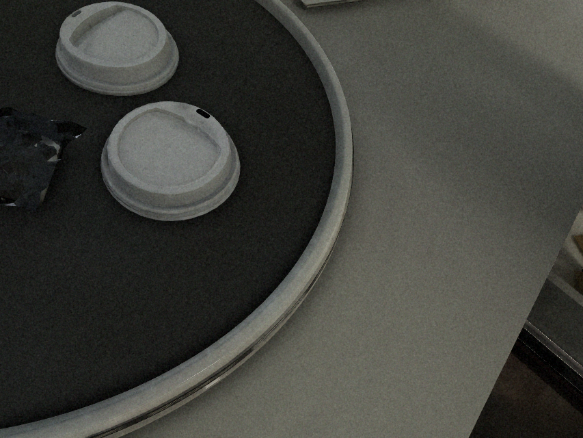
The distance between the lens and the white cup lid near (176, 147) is 22.8 centimeters.
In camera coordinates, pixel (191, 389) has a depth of 18.3 centimeters.
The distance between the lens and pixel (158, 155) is 22.2 centimeters.
